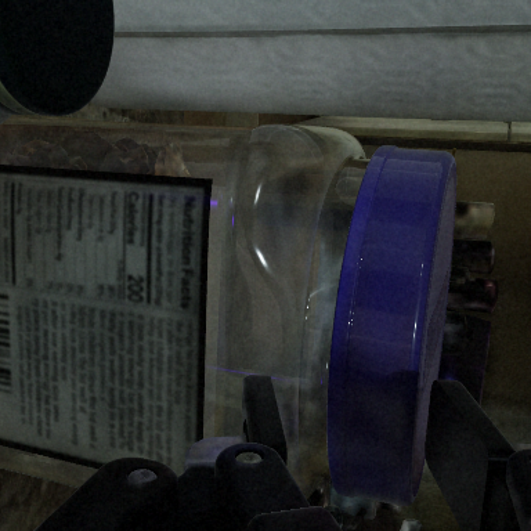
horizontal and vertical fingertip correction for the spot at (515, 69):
0.07m to the right, 0.08m up.
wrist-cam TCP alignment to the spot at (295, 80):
0.00m to the left, 0.08m up.
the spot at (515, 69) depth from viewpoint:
0.24m.
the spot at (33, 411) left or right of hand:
Left.
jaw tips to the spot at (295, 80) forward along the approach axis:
0.13m.
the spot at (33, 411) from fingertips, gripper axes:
0.09m to the left, 0.02m down, 0.05m forward.
